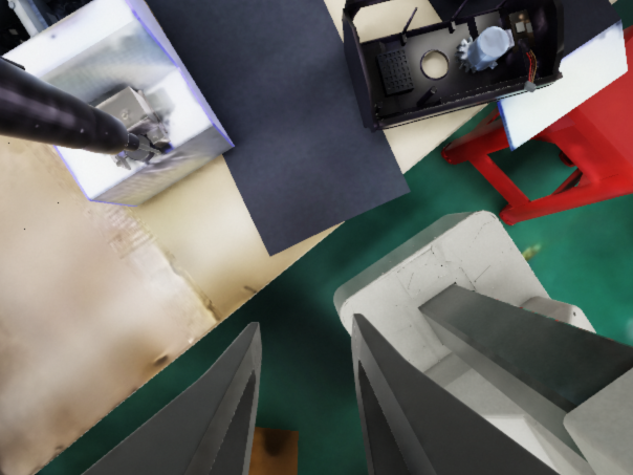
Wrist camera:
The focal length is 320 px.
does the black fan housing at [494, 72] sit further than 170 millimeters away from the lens Yes.
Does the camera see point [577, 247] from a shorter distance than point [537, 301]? No.
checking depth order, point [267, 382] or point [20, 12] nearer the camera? Point [20, 12].
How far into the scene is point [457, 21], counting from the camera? 334 millimeters.
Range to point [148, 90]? 263 millimeters.
